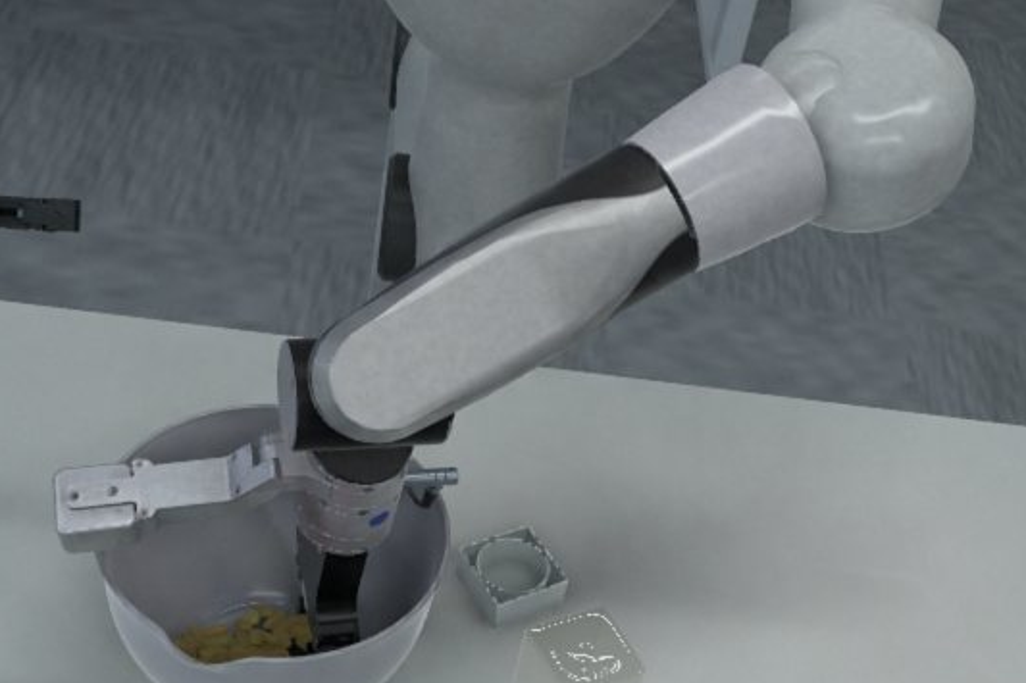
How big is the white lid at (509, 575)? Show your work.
True size ≈ 6.4 cm
Endpoints: (467, 591), (554, 560)
Size in the image = sqrt((554 - 467)^2 + (591 - 560)^2) = 92 px
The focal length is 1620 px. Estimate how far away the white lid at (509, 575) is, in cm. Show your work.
Distance from the camera = focal length * true size / size in the image = 1620 * 6.4 / 92 = 112.7 cm
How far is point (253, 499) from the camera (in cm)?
87.9
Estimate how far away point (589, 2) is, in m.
1.070
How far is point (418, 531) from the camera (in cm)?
103.2
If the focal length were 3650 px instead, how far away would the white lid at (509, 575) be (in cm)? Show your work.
Distance from the camera = focal length * true size / size in the image = 3650 * 6.4 / 92 = 253.9 cm
